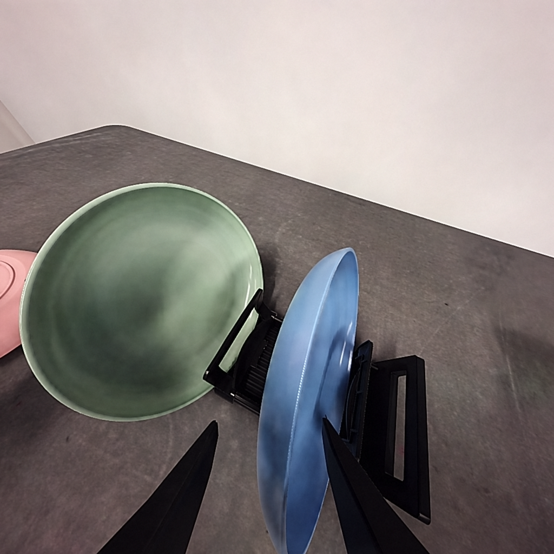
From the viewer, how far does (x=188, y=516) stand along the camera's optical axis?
0.069m

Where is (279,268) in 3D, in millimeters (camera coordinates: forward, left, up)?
(330, -4, 15)

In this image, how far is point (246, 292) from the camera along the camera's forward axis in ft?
0.824

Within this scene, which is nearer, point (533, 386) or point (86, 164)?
point (533, 386)

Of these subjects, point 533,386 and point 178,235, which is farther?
point 533,386

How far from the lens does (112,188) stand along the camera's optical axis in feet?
1.311

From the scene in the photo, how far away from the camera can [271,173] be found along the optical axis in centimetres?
53.1

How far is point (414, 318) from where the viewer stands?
0.304 metres

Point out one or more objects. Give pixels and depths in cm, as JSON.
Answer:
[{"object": "blue plate", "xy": [287, 479], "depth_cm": 6.3}, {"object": "green plate", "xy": [148, 329], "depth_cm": 15.6}]

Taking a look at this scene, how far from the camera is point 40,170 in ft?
1.318

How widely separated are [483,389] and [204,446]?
37.3 cm

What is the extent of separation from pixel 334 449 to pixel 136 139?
82.2cm

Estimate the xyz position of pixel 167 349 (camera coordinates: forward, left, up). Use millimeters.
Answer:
(171, 104, -68)

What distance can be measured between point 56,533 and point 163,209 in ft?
0.905

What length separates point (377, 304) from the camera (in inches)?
12.28

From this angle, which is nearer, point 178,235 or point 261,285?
point 178,235

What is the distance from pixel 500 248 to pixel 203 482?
72.5 cm

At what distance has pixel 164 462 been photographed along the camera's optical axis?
0.569ft
